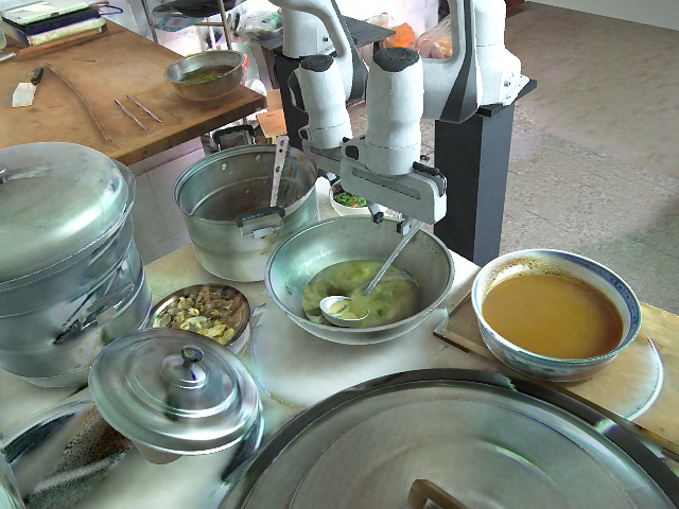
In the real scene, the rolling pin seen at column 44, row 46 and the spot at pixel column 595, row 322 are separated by two hundred four centimetres, point to point.
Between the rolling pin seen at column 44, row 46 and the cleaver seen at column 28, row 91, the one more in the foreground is the cleaver.
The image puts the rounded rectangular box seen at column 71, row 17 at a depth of two hundred eleven centimetres.
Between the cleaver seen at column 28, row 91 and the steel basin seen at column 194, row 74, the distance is fifty-four centimetres.
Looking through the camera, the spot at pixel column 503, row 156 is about one hundred fifty centimetres away.
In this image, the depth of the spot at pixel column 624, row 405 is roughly eighty-two centimetres.
